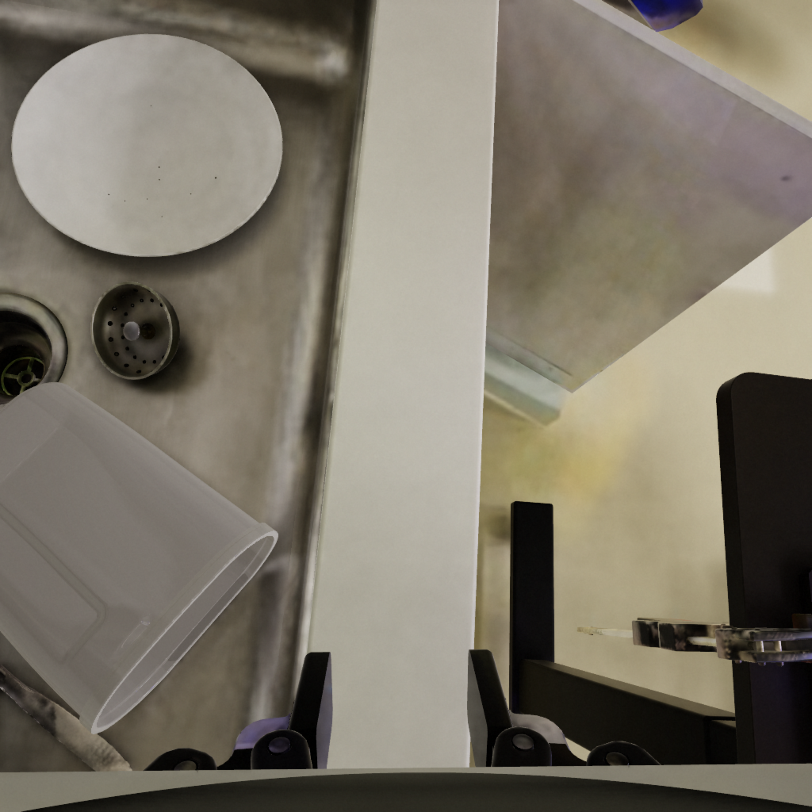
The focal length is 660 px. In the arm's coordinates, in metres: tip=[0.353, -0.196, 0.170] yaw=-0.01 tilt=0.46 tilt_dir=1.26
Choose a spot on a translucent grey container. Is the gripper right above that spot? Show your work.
Translucent grey container: pixel (90, 611)
Going straight down, the gripper lands at: (352, 634)
Gap right in the image: about -0.164 m
Gap up in the image: about 0.012 m
Image right, in the arm's axes = (cos(yaw), sin(yaw)) = (cos(-0.01), sin(-0.01)) = (1.000, -0.010)
Image up, in the arm's axes = (-sin(yaw), cos(yaw)) = (0.010, 1.000)
Move = gap right * image right + gap up * image up = -0.164 * (1.000, -0.010) + 0.012 * (0.010, 1.000) = (-0.164, 0.014) m
Target = tip + move = (0.353, -0.196) + (-0.164, 0.014) = (0.189, -0.182) m
Length of the move = sqrt((-0.164)^2 + 0.014^2) = 0.165 m
Lined up (within 0.02 m)? 0.165 >= 0.02, so no
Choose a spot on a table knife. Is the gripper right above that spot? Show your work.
Table knife: pixel (109, 760)
Going straight down, the gripper lands at: (352, 634)
Gap right in the image: about -0.163 m
Gap up in the image: about -0.092 m
Image right, in the arm's axes = (cos(yaw), sin(yaw)) = (cos(-0.01), sin(-0.01)) = (1.000, -0.010)
Image up, in the arm's axes = (-sin(yaw), cos(yaw)) = (0.010, 1.000)
Move = gap right * image right + gap up * image up = -0.163 * (1.000, -0.010) + (-0.092) * (0.010, 1.000) = (-0.164, -0.090) m
Target = tip + move = (0.353, -0.196) + (-0.164, -0.090) = (0.189, -0.286) m
Length of the move = sqrt((-0.164)^2 + (-0.090)^2) = 0.187 m
Lined up (within 0.02 m)? 0.187 >= 0.02, so no
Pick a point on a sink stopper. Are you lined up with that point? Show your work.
Sink stopper: pixel (152, 328)
Going straight down, the gripper lands at: (352, 634)
Gap right in the image: about -0.165 m
Gap up in the image: about 0.237 m
Image right, in the arm's axes = (cos(yaw), sin(yaw)) = (cos(-0.01), sin(-0.01)) = (1.000, -0.010)
Image up, in the arm's axes = (-sin(yaw), cos(yaw)) = (0.010, 1.000)
Move = gap right * image right + gap up * image up = -0.165 * (1.000, -0.010) + 0.237 * (0.010, 1.000) = (-0.163, 0.239) m
Target = tip + move = (0.353, -0.196) + (-0.163, 0.239) = (0.190, 0.043) m
Length of the move = sqrt((-0.163)^2 + 0.239^2) = 0.289 m
Lined up (within 0.02 m)? 0.289 >= 0.02, so no
